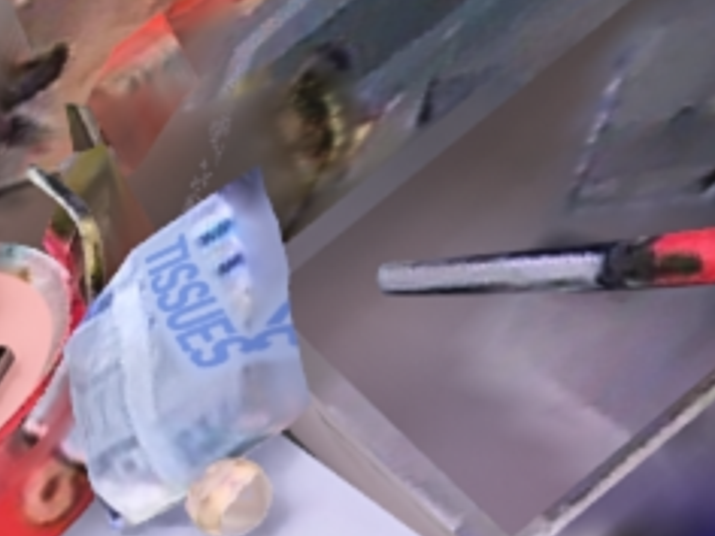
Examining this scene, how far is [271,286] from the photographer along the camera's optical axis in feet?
8.089

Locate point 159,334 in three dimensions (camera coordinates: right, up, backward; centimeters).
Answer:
(-11.4, -3.8, -243.6)

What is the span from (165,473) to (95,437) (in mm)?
47

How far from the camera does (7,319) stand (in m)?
2.528

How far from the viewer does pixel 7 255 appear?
2575 millimetres

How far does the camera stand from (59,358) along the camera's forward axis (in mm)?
2477

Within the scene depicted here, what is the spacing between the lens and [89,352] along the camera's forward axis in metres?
2.449

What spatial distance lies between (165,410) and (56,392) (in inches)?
2.70

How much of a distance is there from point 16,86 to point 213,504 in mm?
553

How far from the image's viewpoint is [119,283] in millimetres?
2460

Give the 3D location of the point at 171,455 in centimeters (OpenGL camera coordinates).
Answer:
(-10.6, -10.7, -243.1)

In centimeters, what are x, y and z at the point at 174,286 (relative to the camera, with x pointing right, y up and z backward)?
(-10.5, -1.0, -244.6)

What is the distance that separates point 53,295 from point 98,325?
0.082 m

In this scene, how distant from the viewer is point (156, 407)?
7.964 ft

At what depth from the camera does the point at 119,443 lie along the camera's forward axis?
7.992 ft

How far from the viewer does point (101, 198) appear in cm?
255.8
